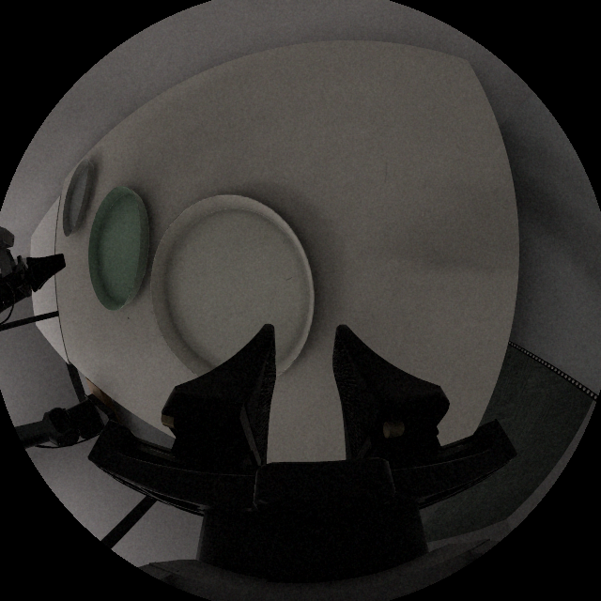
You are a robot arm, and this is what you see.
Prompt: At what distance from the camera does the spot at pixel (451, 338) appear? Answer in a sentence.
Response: It's about 16.2 cm away.

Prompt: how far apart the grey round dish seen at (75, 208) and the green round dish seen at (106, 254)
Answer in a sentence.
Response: The distance is about 26.1 cm.

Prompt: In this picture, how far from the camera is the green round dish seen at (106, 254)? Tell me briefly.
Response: Approximately 24.8 cm.

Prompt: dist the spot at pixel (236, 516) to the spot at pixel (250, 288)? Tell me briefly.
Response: 18.1 cm or so.

